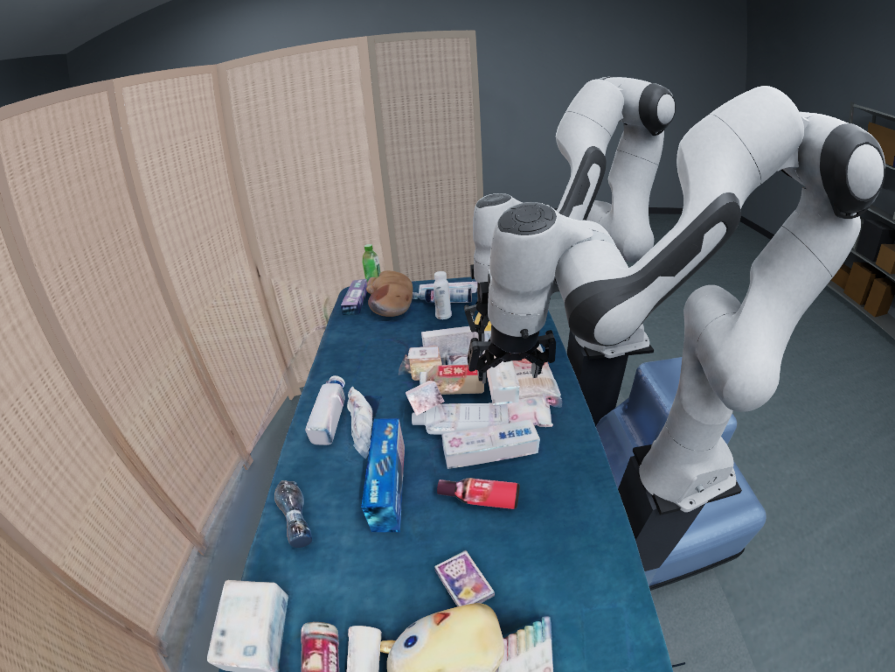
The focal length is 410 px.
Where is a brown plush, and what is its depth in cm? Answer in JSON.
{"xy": [393, 289], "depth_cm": 128.6}
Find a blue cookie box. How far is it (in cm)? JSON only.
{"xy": [375, 506], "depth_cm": 64.7}
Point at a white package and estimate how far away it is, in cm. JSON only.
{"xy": [244, 633], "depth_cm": 46.9}
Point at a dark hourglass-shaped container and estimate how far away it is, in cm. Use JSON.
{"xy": [294, 504], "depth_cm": 70.3}
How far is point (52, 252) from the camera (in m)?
0.741
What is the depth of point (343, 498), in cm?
76.1
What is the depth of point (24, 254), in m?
0.644
